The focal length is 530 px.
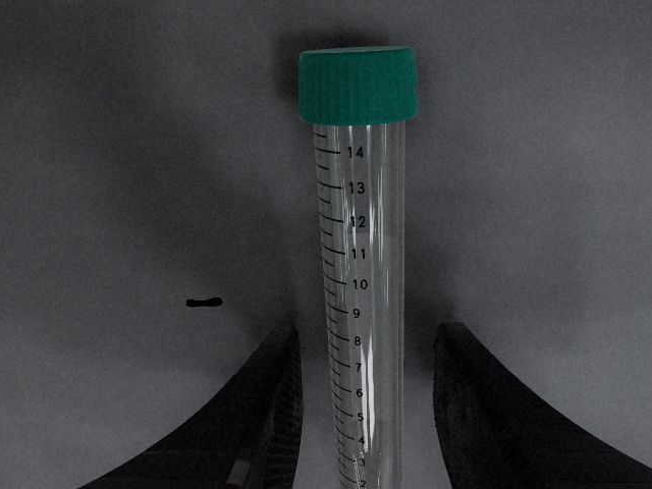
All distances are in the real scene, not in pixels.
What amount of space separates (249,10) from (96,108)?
3.6 cm

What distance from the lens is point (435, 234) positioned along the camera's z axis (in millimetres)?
115

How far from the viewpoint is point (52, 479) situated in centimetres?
14.3

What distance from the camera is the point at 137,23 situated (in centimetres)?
10.2

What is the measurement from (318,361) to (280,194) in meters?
0.04

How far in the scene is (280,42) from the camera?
0.334 feet

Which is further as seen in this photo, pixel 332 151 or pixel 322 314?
pixel 322 314

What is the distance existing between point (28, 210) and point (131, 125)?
31 mm

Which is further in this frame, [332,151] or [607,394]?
[607,394]

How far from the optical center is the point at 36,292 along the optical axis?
0.404ft

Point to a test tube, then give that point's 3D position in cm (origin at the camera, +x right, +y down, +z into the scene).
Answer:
(377, 334), at (1.0, 1.8, 10.4)

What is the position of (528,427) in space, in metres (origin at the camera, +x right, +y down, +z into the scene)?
(0.029, 0.026, 0.075)

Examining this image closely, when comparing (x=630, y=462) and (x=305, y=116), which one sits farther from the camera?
(x=305, y=116)

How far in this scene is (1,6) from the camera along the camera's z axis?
10.2 centimetres

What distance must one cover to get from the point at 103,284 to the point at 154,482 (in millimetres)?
68

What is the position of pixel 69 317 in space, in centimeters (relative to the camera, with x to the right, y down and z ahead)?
(-5.9, 1.7, 12.5)

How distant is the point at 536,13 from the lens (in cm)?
9.8

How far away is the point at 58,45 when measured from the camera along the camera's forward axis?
0.10 meters
